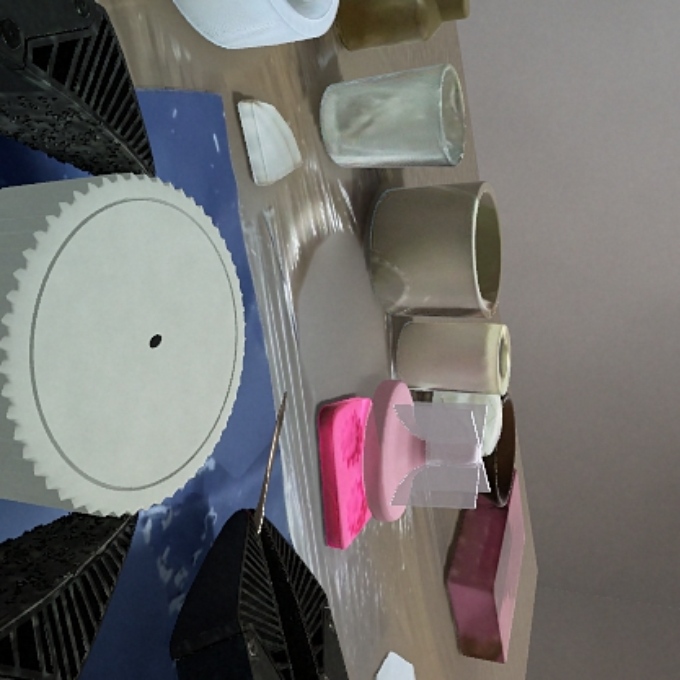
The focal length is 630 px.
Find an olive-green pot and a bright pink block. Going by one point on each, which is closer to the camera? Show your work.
Olive-green pot: pixel (426, 276), depth ≈ 41.3 cm
Bright pink block: pixel (346, 424), depth ≈ 36.6 cm
Depths: 36.6 < 41.3
Closer to the camera: bright pink block
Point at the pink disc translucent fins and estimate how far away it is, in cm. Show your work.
Location: (416, 452)
Opposite edges: (363, 451), (480, 447)
Size in pixels = √((480 − 363)² + (451 − 447)²) = 117 px
Actual size ≈ 7.6 cm
Distance = focal length × actual size / size in pixels = 630 × 7.6 / 117 = 40.9 cm
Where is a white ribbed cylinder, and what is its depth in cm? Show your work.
Location: (77, 387)
Opposite edges: (31, 503), (90, 176)
Size in pixels = √((90 − 31)² + (503 − 176)²) = 332 px
Actual size ≈ 7.6 cm
Distance = focal length × actual size / size in pixels = 630 × 7.6 / 332 = 14.4 cm
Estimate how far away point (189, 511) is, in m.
0.246
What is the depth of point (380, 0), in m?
0.362
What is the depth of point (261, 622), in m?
0.217
